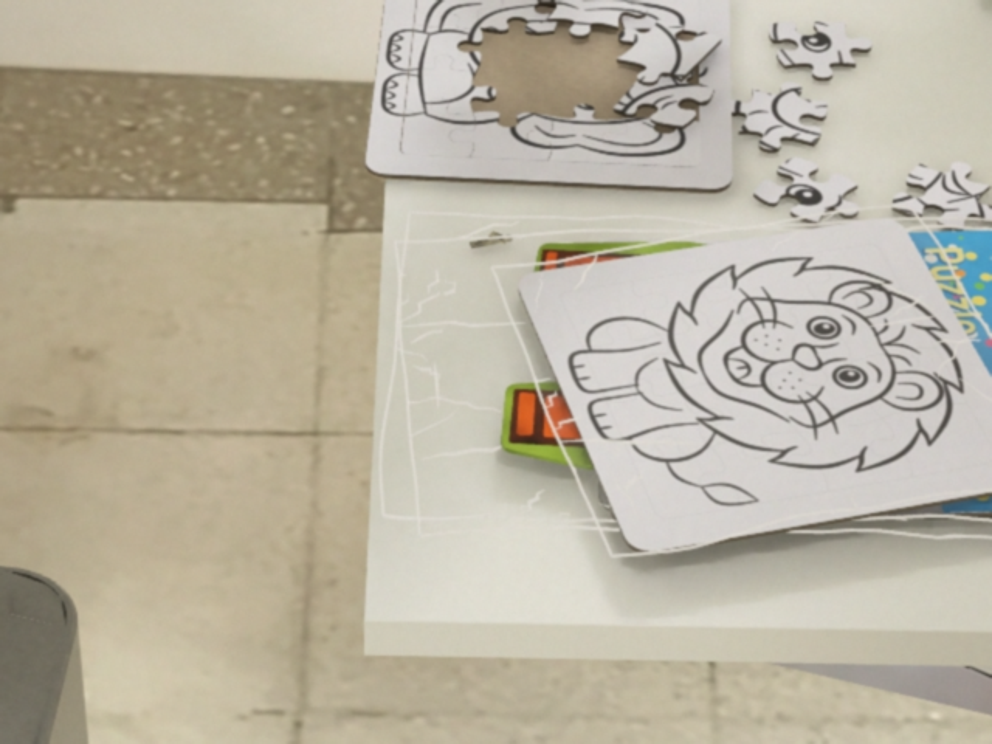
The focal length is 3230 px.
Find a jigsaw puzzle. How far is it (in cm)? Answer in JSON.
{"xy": [417, 134], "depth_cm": 115.1}
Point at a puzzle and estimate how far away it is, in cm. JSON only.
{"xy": [688, 439], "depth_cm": 100.8}
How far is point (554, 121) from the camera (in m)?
1.159
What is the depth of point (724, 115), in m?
1.164
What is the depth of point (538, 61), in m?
1.190
